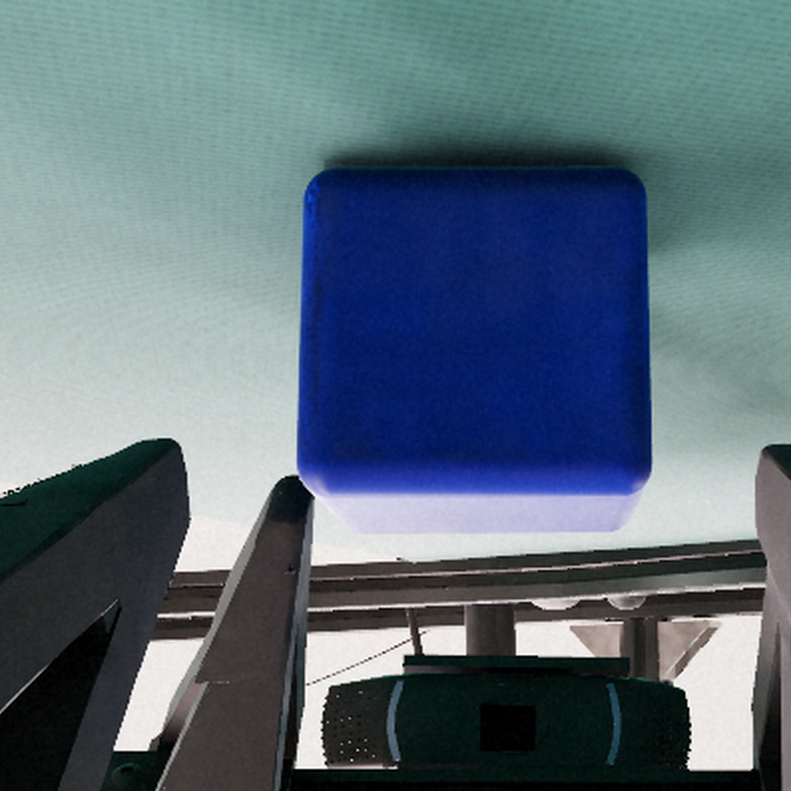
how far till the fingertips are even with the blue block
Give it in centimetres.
0.7 cm
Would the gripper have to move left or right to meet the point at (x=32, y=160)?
Left
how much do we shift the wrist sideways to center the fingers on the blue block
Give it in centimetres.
0.8 cm right
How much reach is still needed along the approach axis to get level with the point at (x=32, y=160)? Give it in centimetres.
2.8 cm
